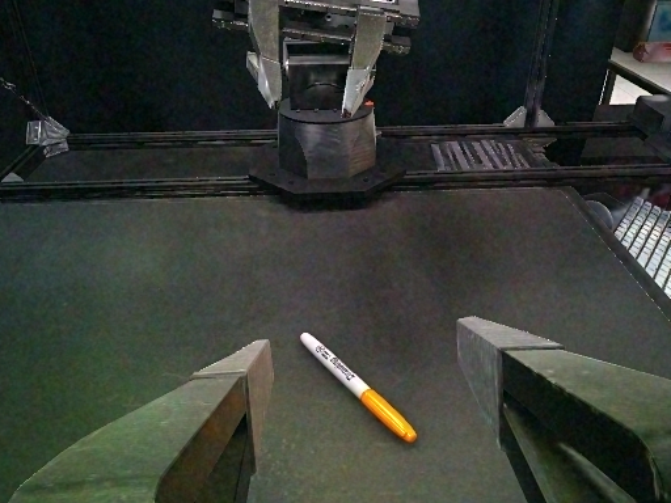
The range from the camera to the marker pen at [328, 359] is 45.8 centimetres.
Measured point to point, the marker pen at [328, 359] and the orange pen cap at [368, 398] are 5.4 centimetres apart.
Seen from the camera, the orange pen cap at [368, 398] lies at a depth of 41.8 centimetres.
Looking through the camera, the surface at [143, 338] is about 49.9 centimetres away.
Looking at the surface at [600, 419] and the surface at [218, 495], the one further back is the surface at [218, 495].
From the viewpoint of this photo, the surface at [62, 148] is 86.3 centimetres away.
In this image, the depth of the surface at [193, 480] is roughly 8.8 centimetres.
